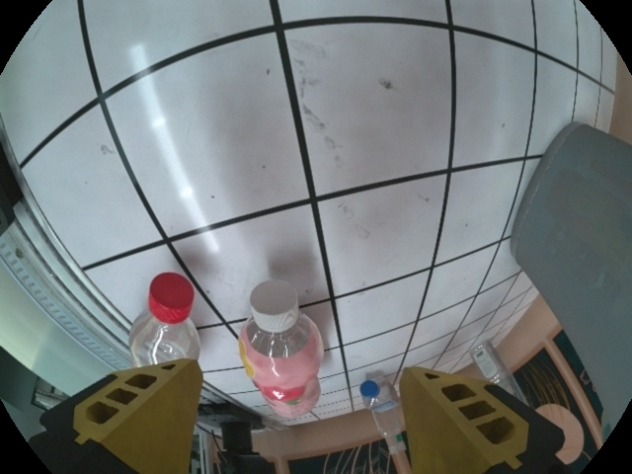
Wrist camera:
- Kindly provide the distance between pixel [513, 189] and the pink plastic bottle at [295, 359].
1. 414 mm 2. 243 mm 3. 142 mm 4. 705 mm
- 2
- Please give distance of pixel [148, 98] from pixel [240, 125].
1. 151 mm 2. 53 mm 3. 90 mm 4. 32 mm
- 2
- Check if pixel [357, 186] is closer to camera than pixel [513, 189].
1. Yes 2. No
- 1
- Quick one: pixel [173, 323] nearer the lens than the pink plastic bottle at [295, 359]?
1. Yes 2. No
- 1
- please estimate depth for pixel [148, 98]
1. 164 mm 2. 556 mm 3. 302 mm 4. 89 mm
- 4
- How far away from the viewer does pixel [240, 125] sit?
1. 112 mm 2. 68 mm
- 1
